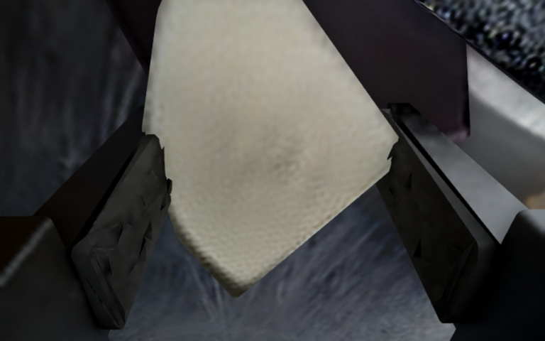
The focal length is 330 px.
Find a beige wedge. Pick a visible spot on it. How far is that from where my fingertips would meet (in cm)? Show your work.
Where the fingertips would meet: at (275, 140), depth ≈ 7.2 cm
Beige wedge: at (235, 197), depth ≈ 6.7 cm
Ahead = object depth - fingertip depth = 6.7 - 7.2 = -0.5 cm
Right of the fingertips ≈ -0.8 cm
Down from the fingertips ≈ 1.2 cm
Total distance = sqrt(ahead^2 + right^2 + down^2) = sqrt((-0.5)^2 + (-0.8)^2 + 1.2^2) = 1.5 cm
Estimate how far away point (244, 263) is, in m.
0.077
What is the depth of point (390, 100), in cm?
8.5
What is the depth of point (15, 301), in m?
0.028
